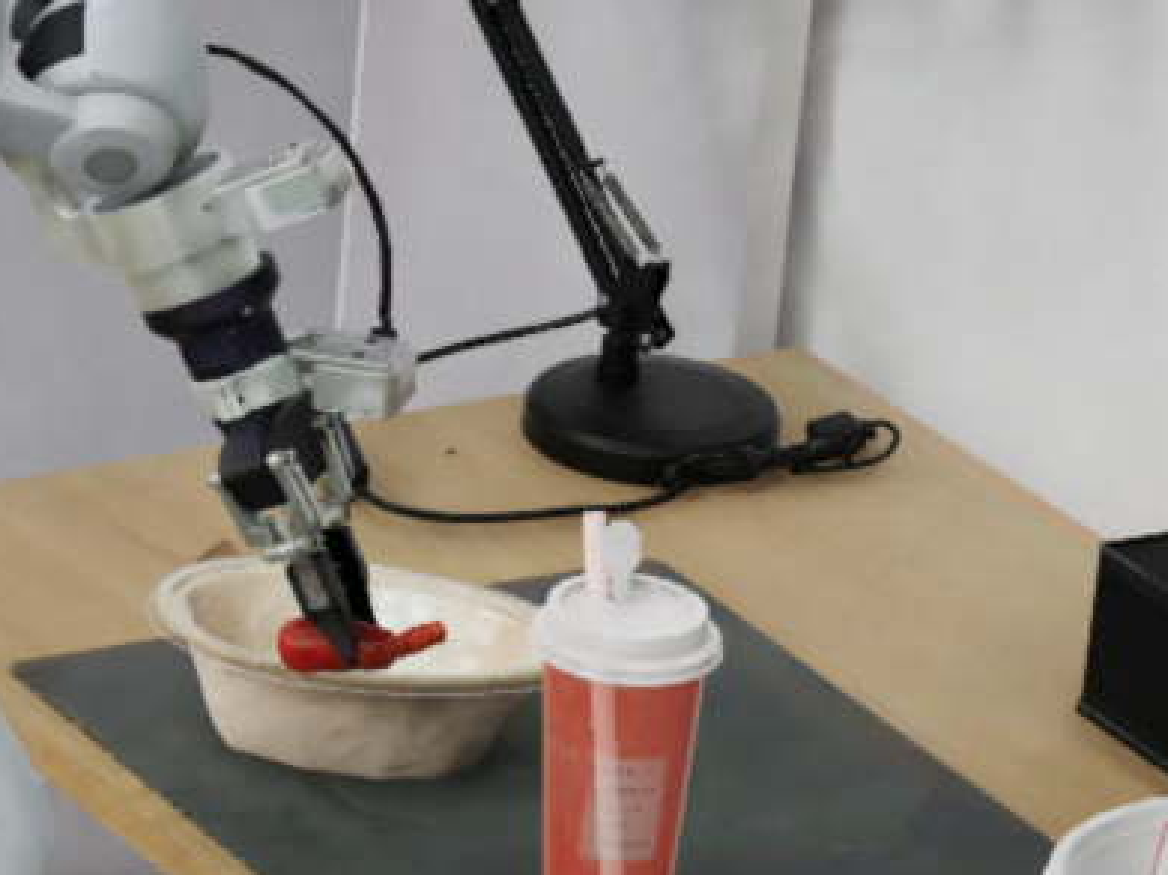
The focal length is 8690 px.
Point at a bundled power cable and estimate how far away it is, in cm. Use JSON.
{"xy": [825, 443], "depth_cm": 479.2}
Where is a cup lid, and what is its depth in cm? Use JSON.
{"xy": [622, 637], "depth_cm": 409.4}
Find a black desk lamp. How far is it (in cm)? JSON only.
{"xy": [622, 437], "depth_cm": 476.3}
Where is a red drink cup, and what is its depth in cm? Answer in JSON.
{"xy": [595, 763], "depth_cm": 412.5}
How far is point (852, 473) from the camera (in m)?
4.810
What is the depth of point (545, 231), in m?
5.097
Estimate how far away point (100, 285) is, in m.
5.170
